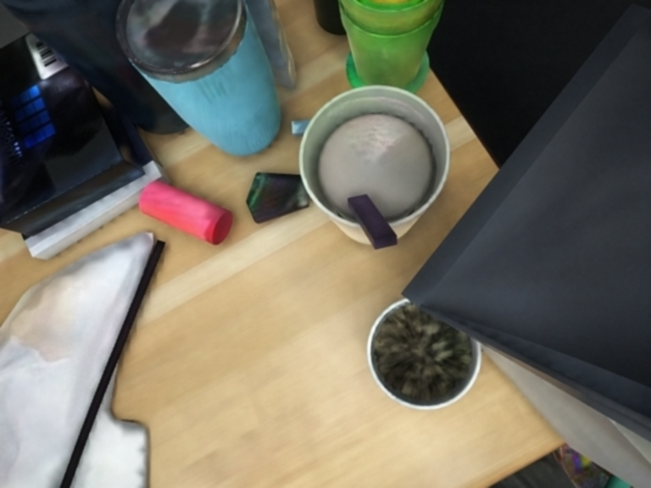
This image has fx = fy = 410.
A straight line from the dark purple bar at pixel [371, 224] to the light blue tumbler at pixel [250, 105] would be 15.1 cm long.
The pink roll at pixel [191, 210] is farther from the camera than the dark purple bar at pixel [371, 224] by 12.4 cm.
The pink roll at pixel [191, 210] and the green plastic tumbler at pixel [387, 24] are 22.3 cm apart.
In the real scene, the surface at [447, 268] and the surface at [141, 13] are separated by 26.4 cm, point to point.
Relative to the camera, the green plastic tumbler at pixel [387, 24] sits at a depth of 30.1 cm.
The distance separating the surface at [333, 244] and the surface at [177, 107] is roughly 17.6 cm.
Comparing the surface at [464, 185] with the light blue tumbler at pixel [250, 105], the nearer to the camera is the light blue tumbler at pixel [250, 105].
Taking the surface at [177, 107] as the reference, the surface at [333, 244] is farther away by 7.7 cm.
